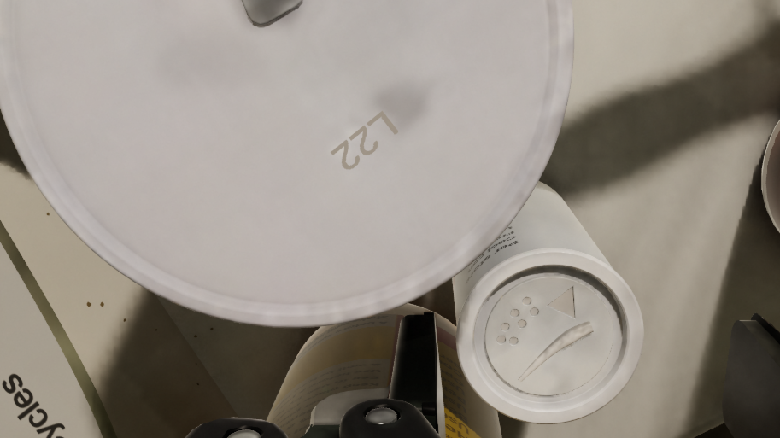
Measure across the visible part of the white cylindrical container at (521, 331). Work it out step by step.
True size ≈ 4.0 cm
Edges: (464, 375), (609, 264)
Size in the image = √((609 - 464)² + (375 - 264)²) = 183 px
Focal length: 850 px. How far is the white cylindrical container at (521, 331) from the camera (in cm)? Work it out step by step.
Distance from the camera = focal length · true size / size in the image = 850 · 4.0 / 183 = 18.6 cm
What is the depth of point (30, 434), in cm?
22.8
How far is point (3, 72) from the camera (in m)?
0.123
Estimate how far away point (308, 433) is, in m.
0.124
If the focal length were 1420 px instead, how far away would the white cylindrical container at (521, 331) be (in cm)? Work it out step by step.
Distance from the camera = focal length · true size / size in the image = 1420 · 4.0 / 183 = 31.0 cm
